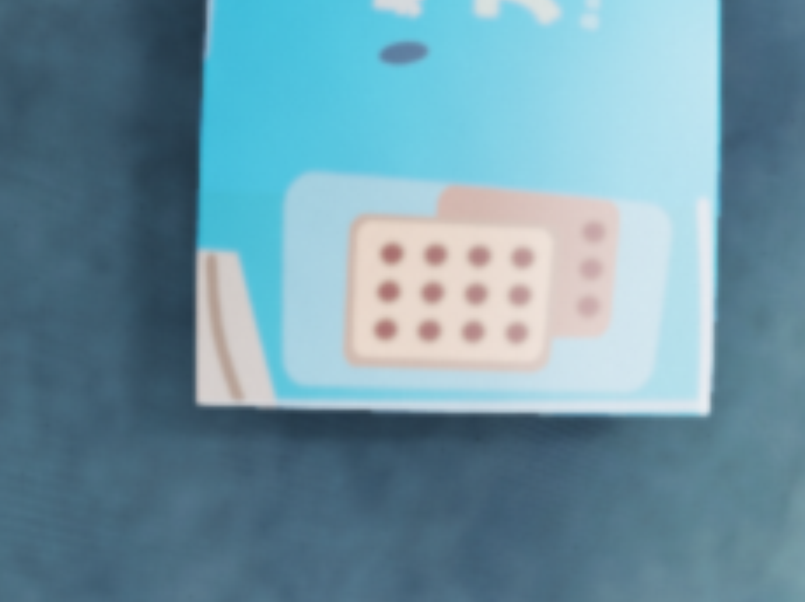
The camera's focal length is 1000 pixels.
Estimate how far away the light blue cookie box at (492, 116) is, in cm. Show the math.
True size ≈ 13.8 cm
Edges: (203, 109), (720, 122)
Size in the image = √((720 - 203)² + (122 - 109)²) = 517 px
Distance = focal length · true size / size in the image = 1000 · 13.8 / 517 = 26.7 cm
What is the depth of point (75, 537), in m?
0.318
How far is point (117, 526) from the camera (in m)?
0.318
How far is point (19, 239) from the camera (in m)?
0.309
